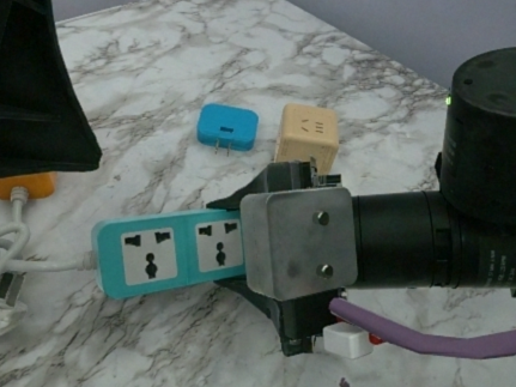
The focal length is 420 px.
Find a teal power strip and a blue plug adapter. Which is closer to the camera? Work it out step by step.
Teal power strip: pixel (216, 242), depth ≈ 29.5 cm
Blue plug adapter: pixel (234, 127), depth ≈ 45.7 cm
Depths: 29.5 < 45.7
Closer: teal power strip
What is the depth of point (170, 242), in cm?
28.0
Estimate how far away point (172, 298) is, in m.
0.336
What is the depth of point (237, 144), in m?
0.450
